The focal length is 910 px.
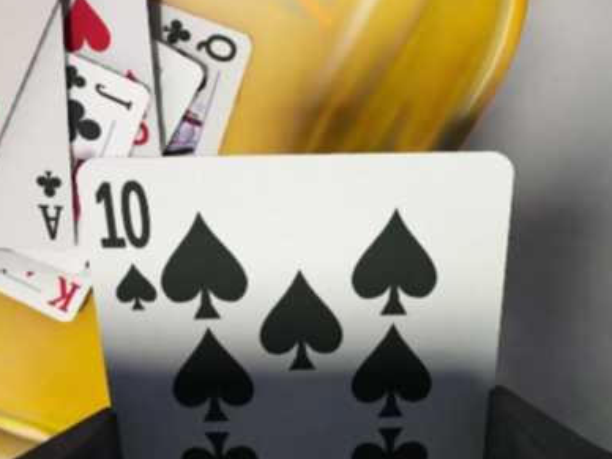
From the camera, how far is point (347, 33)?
0.235m

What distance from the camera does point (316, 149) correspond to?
0.244 m

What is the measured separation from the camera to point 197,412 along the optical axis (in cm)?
13.4

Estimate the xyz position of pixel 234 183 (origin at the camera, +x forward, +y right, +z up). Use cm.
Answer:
(11.9, -0.9, 0.6)

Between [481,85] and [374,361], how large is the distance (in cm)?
7.2

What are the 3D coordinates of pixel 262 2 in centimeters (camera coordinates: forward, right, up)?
(23.2, -1.1, 5.7)

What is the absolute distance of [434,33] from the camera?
0.211 meters

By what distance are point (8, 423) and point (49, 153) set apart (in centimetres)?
10.1

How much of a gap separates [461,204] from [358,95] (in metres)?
0.120

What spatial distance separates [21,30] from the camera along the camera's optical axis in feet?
0.712

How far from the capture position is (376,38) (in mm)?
233

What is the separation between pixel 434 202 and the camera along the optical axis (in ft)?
0.393

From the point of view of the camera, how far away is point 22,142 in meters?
0.231

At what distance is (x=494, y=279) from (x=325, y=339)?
0.025m

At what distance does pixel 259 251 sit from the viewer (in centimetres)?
12.3

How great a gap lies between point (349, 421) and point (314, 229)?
3.2cm

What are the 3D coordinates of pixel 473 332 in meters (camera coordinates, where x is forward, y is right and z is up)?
(0.128, 0.024, -0.015)

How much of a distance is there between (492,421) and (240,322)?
3.9cm
